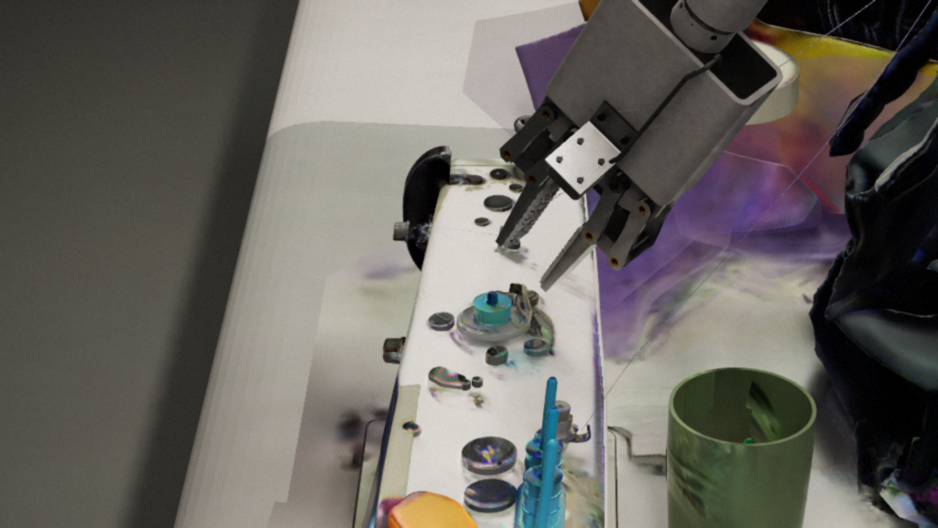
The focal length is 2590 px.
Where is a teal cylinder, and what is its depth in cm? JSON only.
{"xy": [504, 311], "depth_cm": 152.1}
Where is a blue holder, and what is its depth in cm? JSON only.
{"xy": [546, 434], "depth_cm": 132.6}
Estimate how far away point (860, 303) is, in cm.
176.1
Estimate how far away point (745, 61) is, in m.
1.35
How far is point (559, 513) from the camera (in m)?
1.36
